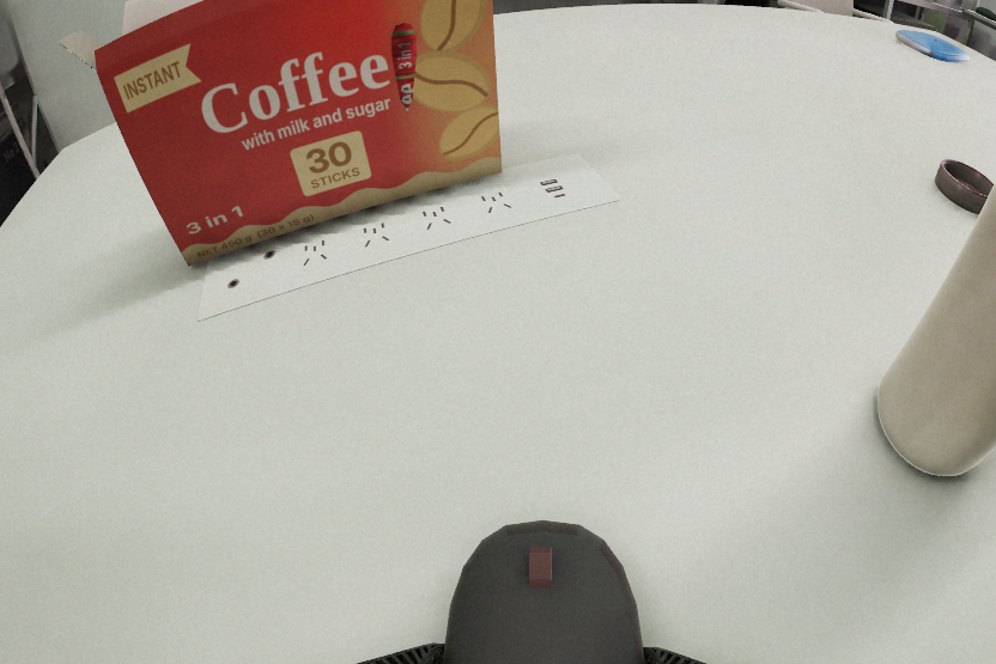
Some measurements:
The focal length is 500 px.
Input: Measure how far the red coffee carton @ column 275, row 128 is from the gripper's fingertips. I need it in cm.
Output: about 30.1 cm
